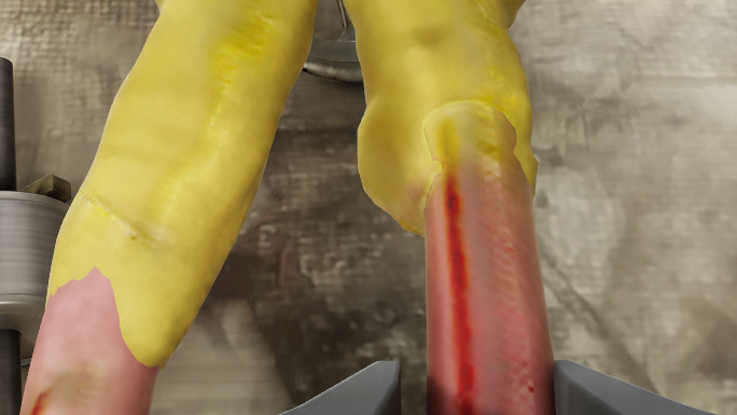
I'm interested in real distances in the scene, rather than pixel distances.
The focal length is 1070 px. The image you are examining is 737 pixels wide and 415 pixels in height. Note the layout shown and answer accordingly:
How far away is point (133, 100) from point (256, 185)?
0.02 metres

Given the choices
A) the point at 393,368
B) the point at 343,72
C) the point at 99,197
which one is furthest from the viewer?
the point at 343,72

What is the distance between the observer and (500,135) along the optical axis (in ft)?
0.40

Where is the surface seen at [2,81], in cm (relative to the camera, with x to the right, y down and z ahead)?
(-10.1, -3.5, 29.9)

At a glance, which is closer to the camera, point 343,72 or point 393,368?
point 393,368

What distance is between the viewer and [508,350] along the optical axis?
0.351 ft

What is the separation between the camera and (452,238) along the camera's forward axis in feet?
0.37

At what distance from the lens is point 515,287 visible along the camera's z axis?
4.38 inches

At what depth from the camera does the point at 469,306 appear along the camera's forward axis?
10.9 cm

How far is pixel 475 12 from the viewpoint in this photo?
13.0cm

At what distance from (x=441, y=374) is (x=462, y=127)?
0.03 meters

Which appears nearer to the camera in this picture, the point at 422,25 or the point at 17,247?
the point at 422,25

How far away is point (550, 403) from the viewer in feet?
0.35

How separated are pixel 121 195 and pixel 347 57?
0.19m

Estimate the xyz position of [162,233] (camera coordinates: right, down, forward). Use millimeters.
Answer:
(-25, 3, 129)

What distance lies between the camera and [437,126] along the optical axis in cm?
12.1
